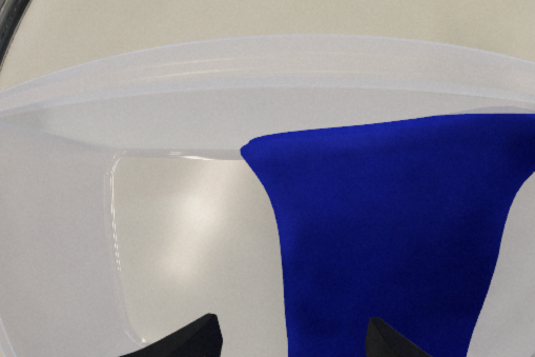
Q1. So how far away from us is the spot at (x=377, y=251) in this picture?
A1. Roughly 9.0 cm.

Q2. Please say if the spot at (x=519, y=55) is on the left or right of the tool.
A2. Right.

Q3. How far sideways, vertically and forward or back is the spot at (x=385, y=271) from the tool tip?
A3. Right: 3.5 cm, up: 1.0 cm and forward: 2.1 cm.

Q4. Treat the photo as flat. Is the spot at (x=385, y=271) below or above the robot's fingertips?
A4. Above.

